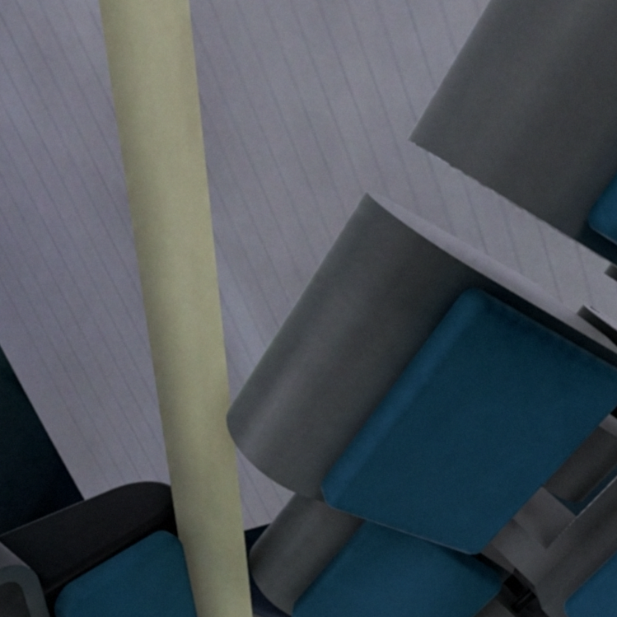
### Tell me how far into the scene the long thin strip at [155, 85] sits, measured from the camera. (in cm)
Roughly 6.7 cm.

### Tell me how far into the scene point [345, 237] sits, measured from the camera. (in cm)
Roughly 5.0 cm.

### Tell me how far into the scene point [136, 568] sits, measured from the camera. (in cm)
Roughly 7.7 cm.

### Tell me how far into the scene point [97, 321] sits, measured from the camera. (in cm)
Roughly 23.9 cm.

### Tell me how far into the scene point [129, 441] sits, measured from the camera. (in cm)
Roughly 25.2 cm.

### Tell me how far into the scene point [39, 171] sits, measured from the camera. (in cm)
Roughly 22.6 cm.

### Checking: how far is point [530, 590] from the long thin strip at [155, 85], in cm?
It comes to 8.0 cm.

